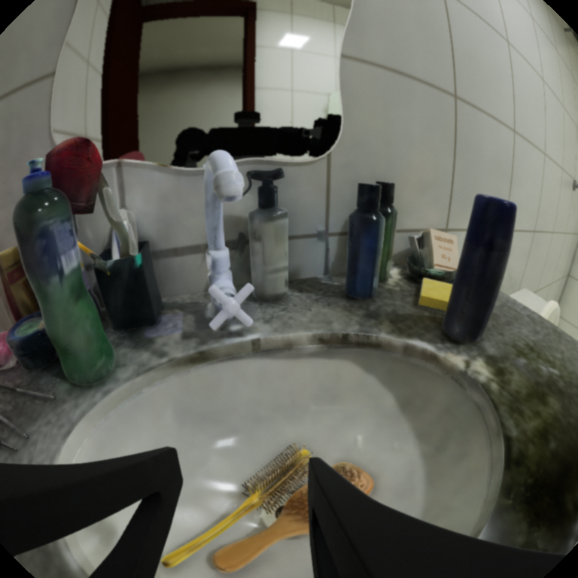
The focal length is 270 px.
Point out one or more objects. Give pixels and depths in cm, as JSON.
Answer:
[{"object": "dark toothbrush holder", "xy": [133, 289], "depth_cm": 26.8}, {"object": "dark blue bottle", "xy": [463, 301], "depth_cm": 24.6}, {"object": "yellow round brush", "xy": [176, 556], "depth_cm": 12.2}, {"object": "green bottle", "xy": [80, 323], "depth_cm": 18.1}, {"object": "soap dispenser bottle", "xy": [273, 264], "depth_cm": 32.7}]

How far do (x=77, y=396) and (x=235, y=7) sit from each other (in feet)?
1.632

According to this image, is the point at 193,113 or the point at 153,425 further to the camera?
the point at 193,113

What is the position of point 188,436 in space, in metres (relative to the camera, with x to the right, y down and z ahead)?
(-0.115, 0.168, 0.256)

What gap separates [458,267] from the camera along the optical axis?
0.832 feet

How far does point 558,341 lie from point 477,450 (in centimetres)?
23.9

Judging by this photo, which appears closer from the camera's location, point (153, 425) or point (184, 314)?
point (153, 425)

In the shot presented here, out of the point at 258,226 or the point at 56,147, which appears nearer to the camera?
the point at 56,147

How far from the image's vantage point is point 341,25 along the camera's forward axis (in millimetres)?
251

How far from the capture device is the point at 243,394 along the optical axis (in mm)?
295

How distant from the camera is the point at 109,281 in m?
0.254

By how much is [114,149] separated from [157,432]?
0.339 meters

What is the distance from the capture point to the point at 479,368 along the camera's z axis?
22.1cm

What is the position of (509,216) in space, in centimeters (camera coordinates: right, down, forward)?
(21.7, -7.2, 19.1)

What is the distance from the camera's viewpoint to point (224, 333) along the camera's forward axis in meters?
0.290

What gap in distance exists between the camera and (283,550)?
0.172 m

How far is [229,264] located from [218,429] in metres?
0.195

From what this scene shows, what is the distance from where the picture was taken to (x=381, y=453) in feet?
0.841
